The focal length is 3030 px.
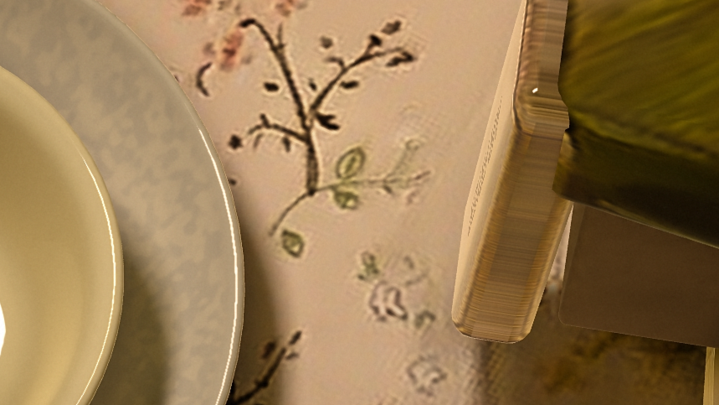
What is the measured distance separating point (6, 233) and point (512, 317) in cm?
11.3

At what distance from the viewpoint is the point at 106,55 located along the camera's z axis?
0.649 m

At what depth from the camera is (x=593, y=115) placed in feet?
1.714

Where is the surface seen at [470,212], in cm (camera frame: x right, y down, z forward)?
(2.2, 0.2, 60.6)

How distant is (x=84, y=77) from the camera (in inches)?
25.69

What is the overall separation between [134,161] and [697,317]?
12.9cm

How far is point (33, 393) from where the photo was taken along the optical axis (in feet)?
2.051

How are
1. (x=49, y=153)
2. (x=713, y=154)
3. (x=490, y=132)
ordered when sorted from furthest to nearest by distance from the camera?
(x=49, y=153), (x=490, y=132), (x=713, y=154)

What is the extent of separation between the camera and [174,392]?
625 millimetres

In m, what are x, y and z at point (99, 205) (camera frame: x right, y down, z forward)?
(-0.053, 0.001, 0.615)

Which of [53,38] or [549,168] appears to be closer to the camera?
[549,168]

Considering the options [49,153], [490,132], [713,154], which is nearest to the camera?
[713,154]

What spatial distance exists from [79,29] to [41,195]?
4.2cm

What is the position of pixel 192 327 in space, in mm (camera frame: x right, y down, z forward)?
(-35, 26, 629)

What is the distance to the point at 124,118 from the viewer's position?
0.649 m

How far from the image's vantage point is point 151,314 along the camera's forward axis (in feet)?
2.097

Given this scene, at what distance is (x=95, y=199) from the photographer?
0.616 metres

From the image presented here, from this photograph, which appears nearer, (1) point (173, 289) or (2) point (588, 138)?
(2) point (588, 138)

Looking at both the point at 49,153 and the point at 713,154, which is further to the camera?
the point at 49,153

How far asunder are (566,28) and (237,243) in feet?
0.402

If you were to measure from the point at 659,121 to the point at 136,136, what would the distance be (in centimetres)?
16.0

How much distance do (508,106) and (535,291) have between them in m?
0.073

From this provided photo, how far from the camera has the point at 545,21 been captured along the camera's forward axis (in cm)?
52.9
